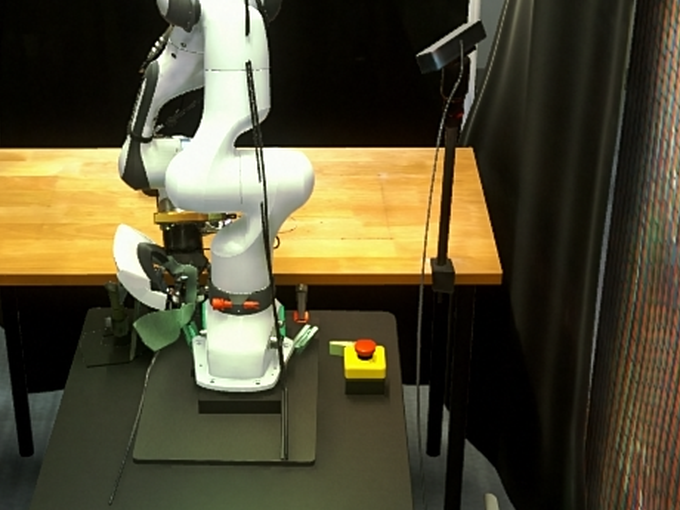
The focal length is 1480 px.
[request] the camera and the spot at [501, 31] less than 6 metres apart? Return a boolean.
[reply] true
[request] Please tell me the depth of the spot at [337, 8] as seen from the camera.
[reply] 3.64 metres
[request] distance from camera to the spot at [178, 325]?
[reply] 2.78 metres
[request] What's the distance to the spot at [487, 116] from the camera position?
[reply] 3.52 metres
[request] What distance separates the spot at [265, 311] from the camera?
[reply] 2.62 metres
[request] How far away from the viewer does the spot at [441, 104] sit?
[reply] 3.76 metres
